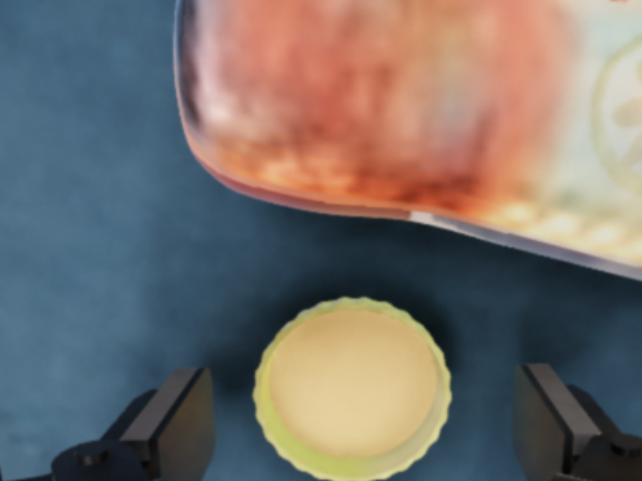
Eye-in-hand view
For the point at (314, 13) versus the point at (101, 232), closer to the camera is the point at (314, 13).
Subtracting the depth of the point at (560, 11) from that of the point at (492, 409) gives 7.4 centimetres.
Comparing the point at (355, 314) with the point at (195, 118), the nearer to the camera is the point at (195, 118).
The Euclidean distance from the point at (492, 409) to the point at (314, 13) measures 11.5 centimetres.
